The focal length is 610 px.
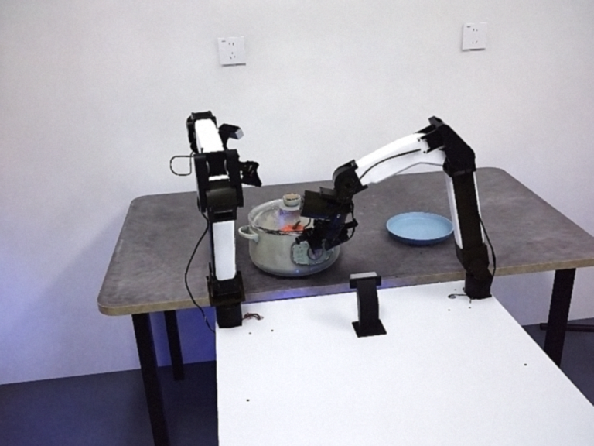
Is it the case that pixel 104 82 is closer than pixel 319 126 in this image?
Yes

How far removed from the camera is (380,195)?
2.127 m

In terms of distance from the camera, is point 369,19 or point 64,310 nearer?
point 369,19

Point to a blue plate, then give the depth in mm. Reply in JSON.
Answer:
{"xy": [404, 228], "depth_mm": 1860}

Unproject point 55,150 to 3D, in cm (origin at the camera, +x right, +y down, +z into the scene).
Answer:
(-83.4, -25.0, 211.6)

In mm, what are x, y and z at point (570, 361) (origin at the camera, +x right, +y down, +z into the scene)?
(1092, 552, 2449)

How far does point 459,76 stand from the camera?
220.0cm

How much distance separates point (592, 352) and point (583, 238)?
956 millimetres

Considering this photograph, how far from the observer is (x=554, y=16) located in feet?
7.081

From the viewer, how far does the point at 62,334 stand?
94.73 inches

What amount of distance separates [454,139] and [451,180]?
10.0 centimetres

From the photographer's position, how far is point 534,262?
1642 millimetres

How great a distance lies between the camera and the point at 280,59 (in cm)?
209.3

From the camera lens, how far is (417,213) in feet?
6.262

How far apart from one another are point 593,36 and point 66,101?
186.6 centimetres

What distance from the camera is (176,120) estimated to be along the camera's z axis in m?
2.130

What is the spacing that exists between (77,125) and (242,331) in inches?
43.47

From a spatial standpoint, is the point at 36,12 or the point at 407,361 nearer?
the point at 407,361
